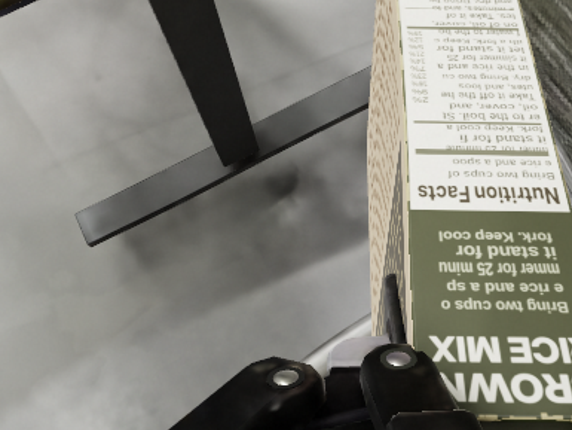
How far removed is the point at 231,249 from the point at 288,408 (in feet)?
4.12

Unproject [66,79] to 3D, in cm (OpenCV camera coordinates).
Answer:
(-42.1, -25.9, 148.2)

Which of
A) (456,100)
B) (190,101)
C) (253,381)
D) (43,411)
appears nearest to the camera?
(253,381)

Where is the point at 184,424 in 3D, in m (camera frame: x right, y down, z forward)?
(-0.014, 0.029, 0.106)

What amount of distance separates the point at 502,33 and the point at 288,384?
10.9 cm

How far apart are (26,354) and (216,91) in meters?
0.62

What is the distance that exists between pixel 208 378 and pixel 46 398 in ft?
0.91

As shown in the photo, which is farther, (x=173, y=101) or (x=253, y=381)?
(x=173, y=101)

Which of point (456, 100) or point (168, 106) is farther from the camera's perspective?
point (168, 106)

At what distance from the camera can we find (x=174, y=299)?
1.34 metres

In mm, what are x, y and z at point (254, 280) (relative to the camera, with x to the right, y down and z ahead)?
(-55, 115, 1342)

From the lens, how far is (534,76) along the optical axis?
0.561 ft

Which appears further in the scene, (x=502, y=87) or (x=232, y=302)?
(x=232, y=302)

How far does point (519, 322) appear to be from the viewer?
0.13m

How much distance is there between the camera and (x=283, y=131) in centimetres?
128.8

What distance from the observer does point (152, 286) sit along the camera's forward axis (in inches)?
53.22

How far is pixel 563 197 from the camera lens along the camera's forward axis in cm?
14.6

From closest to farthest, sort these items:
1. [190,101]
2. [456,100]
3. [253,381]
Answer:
[253,381] < [456,100] < [190,101]

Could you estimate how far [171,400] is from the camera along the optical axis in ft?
4.24

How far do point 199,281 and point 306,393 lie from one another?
4.091 ft

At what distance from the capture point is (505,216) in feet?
0.47

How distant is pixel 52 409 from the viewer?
1301 mm

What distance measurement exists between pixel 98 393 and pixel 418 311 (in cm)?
125.5
